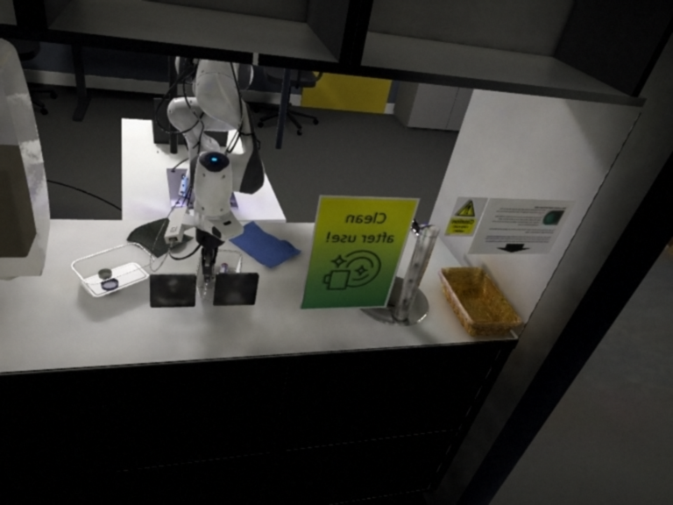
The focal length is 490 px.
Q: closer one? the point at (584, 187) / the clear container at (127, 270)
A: the point at (584, 187)
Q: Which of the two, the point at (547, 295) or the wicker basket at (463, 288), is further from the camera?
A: the wicker basket at (463, 288)
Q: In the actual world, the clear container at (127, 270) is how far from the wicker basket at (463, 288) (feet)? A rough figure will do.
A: 3ft
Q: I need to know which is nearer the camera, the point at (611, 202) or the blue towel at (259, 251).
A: the point at (611, 202)
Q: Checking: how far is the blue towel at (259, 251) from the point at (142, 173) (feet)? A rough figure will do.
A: 3ft
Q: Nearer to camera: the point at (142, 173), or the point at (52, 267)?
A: the point at (52, 267)
